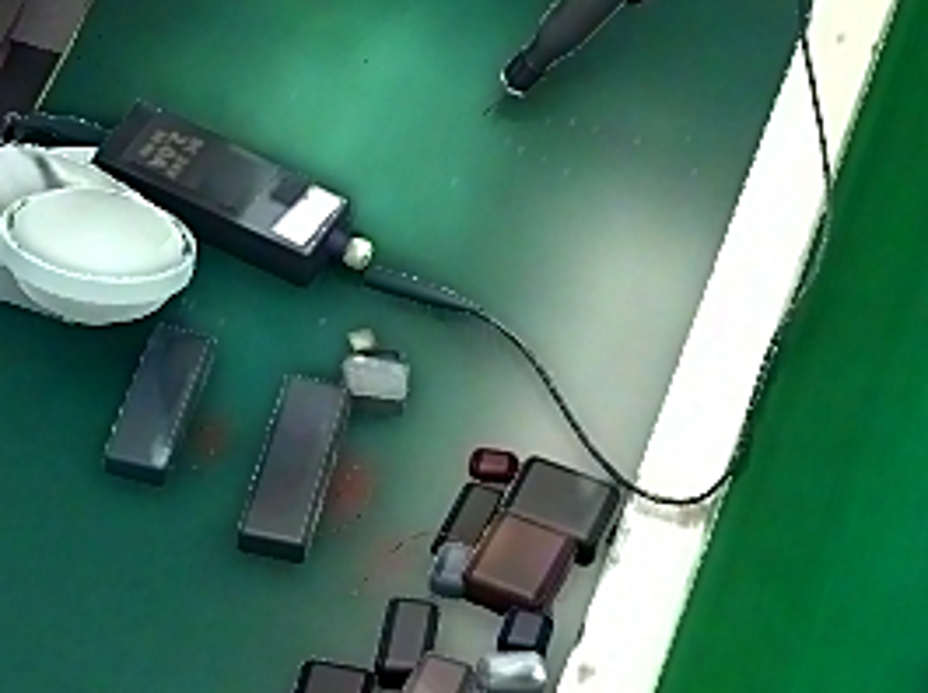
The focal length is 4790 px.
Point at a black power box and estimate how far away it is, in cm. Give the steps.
Location: (285, 243)
Endpoints: (108, 136), (367, 265)
Apparent span = √((367 - 108)² + (265 - 136)²) = 289 px
Actual span ≈ 16.2 cm
Distance = focal length · actual span / apparent span = 4790 · 16.2 / 289 = 268.5 cm
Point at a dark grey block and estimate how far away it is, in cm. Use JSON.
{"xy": [271, 512], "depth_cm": 252.6}
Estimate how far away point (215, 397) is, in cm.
258.9
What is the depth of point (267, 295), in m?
2.64
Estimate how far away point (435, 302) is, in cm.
263.9
